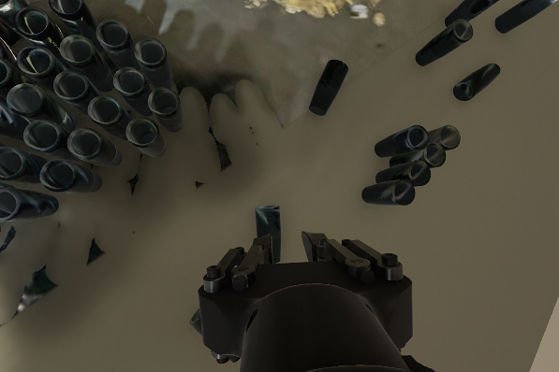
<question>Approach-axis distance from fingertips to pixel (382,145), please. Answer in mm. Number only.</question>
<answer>58</answer>
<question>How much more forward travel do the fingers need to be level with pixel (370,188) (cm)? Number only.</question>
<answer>4.7</answer>
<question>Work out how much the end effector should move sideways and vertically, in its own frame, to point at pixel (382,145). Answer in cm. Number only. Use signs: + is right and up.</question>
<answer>[10.3, 8.2]</answer>
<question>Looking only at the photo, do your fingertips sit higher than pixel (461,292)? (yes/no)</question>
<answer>Yes.</answer>
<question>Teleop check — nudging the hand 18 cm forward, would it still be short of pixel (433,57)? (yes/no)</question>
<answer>No.</answer>
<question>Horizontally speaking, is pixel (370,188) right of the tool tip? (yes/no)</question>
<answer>Yes.</answer>
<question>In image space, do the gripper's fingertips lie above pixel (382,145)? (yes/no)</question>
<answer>No.</answer>
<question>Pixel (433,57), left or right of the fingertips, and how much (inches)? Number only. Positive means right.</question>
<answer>6.6</answer>
